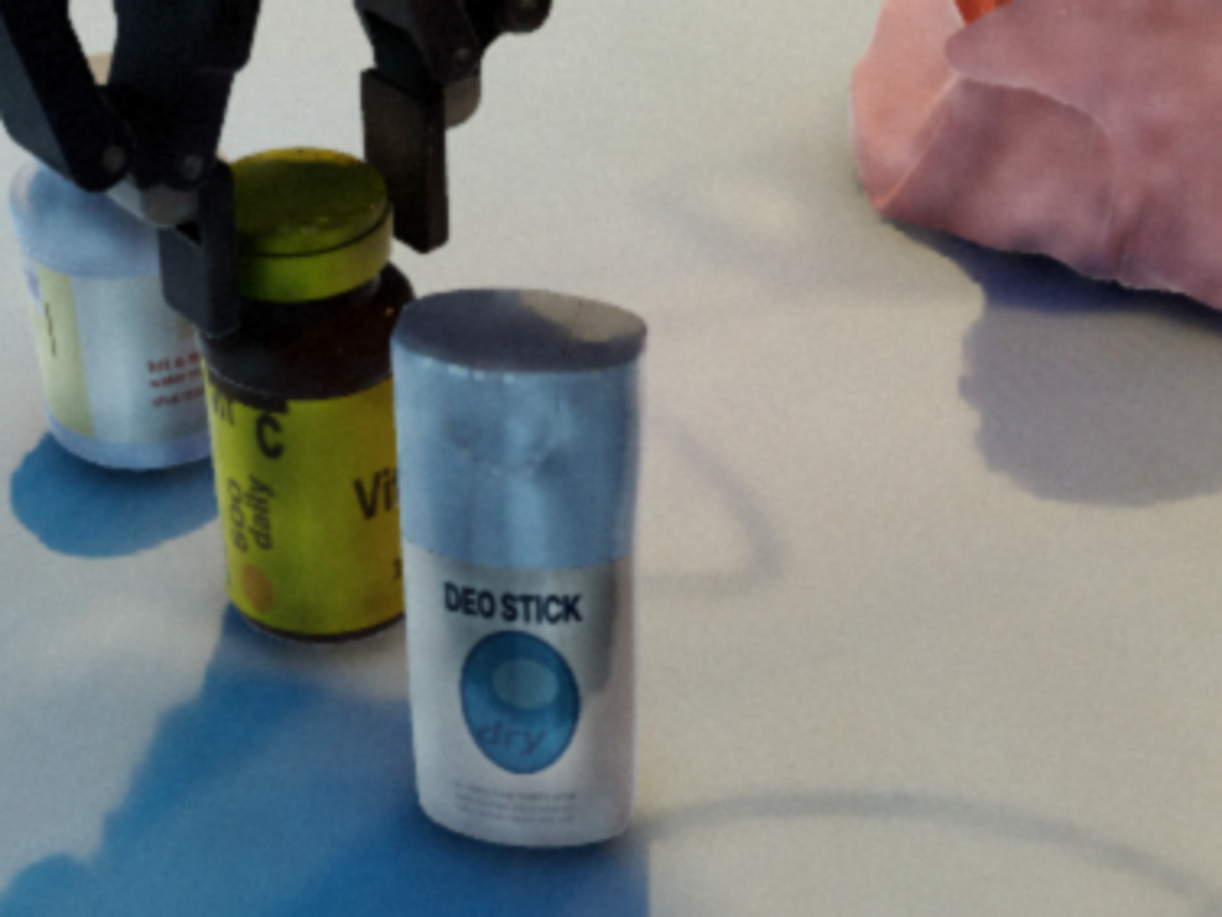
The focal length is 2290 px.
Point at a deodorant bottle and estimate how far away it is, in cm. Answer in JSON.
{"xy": [495, 684], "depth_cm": 45.4}
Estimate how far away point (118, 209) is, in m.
0.545
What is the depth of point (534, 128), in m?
0.742
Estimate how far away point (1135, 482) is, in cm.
58.6
